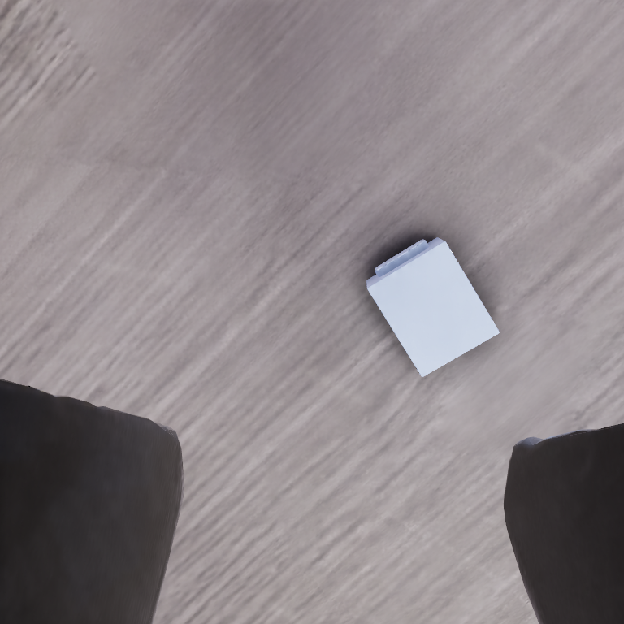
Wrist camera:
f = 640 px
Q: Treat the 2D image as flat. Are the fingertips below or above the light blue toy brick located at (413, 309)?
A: In the 2D image, the fingertips are below the light blue toy brick located at (413, 309).
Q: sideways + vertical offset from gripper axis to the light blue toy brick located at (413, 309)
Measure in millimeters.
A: Move the gripper 19 millimeters to the right and 20 millimeters down.
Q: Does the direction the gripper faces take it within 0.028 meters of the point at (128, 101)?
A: no
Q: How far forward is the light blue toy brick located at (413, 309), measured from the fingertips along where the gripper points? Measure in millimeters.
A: About 66 millimeters along the axis.
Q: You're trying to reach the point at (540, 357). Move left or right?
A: For the point at (540, 357), it's right.
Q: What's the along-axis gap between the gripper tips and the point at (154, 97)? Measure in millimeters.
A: Approximately 98 millimeters.
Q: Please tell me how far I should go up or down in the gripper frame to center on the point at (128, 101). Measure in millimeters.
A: For the arm to point straight at the point at (128, 101), its up/down shift in the gripper's own frame is 20 millimeters up.
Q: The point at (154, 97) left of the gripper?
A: yes
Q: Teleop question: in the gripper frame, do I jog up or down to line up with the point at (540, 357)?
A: For pointing at the point at (540, 357), the required vertical shift in the gripper's frame is down.
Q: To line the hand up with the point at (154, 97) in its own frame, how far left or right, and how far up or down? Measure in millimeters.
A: To line the gripper up with the point at (154, 97) in its own frame, it should move 41 millimeters to the left and 20 millimeters up.
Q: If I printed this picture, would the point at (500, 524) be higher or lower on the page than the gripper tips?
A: In the picture, the point at (500, 524) appears lower than the gripper tips.
